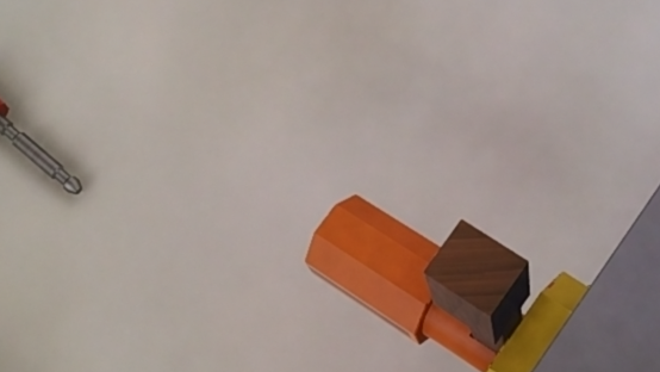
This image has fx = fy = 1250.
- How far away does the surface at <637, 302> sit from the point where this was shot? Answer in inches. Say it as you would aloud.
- Seven inches.
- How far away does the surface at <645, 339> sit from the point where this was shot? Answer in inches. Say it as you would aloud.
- Seven inches.
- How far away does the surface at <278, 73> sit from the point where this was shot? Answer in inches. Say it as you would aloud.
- Eighteen inches.
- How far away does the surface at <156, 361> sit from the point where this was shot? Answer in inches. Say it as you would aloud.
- Seventeen inches.
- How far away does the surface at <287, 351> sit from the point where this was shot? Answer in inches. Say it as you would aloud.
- Sixteen inches.
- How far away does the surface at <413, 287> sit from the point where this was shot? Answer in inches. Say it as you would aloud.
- Ten inches.
